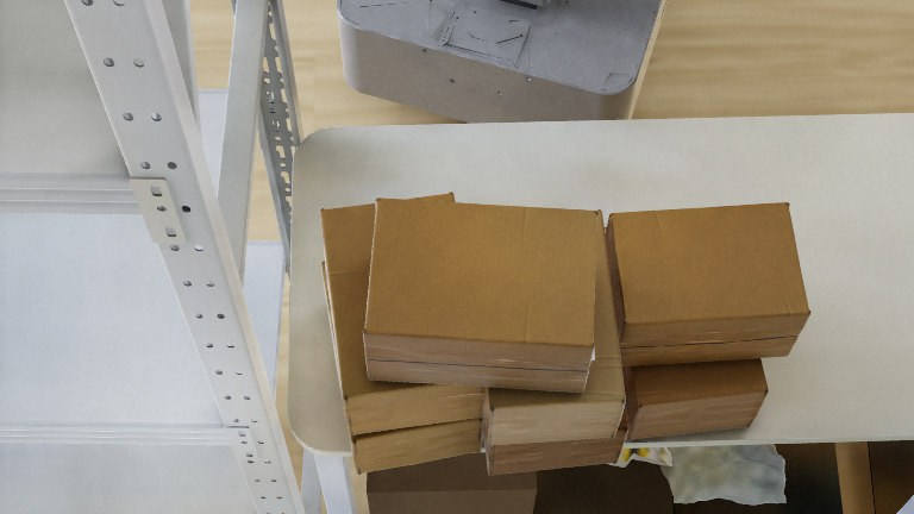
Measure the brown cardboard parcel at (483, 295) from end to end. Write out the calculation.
True size ≈ 18.9 cm
Endpoints: (369, 288), (593, 302)
Size in the image = √((593 - 369)² + (302 - 288)²) = 224 px
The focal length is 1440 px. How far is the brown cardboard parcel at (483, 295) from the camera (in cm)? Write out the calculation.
Depth = focal length · true size / size in the image = 1440 · 18.9 / 224 = 121.5 cm
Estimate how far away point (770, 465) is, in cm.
190.9
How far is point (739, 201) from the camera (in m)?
1.603
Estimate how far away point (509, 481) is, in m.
1.796
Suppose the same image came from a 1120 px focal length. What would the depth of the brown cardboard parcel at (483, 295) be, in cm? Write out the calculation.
Depth = focal length · true size / size in the image = 1120 · 18.9 / 224 = 94.5 cm
